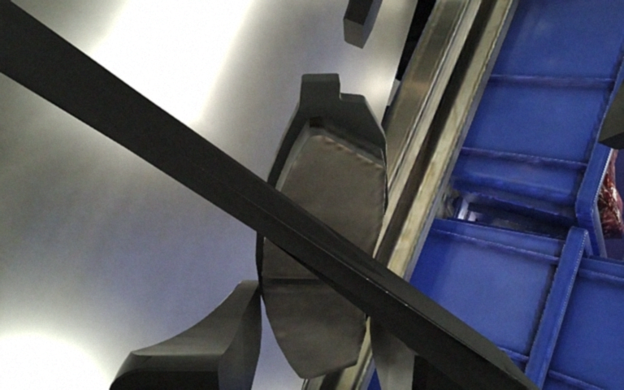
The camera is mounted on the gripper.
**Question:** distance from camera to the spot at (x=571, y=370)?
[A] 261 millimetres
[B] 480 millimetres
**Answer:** B

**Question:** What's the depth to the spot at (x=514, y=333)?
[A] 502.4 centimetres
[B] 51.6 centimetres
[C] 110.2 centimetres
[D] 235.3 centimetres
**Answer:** B

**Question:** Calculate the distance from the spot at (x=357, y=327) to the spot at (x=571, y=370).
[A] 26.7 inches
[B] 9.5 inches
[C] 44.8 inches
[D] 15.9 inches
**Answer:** D

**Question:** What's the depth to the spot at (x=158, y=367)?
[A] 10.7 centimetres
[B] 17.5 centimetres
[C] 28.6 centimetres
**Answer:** A

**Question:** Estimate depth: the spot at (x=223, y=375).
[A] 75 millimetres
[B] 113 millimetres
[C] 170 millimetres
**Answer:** B

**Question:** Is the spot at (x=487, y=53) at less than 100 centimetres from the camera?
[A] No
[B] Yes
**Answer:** B

